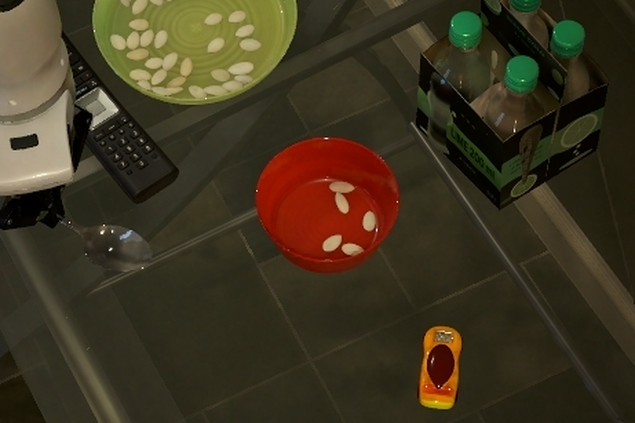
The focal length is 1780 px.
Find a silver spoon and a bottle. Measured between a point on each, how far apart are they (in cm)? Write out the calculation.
Silver spoon: at (103, 252), depth ≈ 151.7 cm
Bottle: at (470, 76), depth ≈ 144.9 cm
Offset in the image plane ≈ 33.5 cm
Depth offset = 151.7 − 144.9 = 6.8 cm
Straight-line distance = √(offset in the image plane² + depth offset²) = √(33.5² + 6.8²) = 34.2 cm
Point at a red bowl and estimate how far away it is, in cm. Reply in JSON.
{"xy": [289, 178], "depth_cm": 152.5}
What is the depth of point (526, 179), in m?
1.498
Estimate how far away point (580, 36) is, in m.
1.398
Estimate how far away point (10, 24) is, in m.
1.232
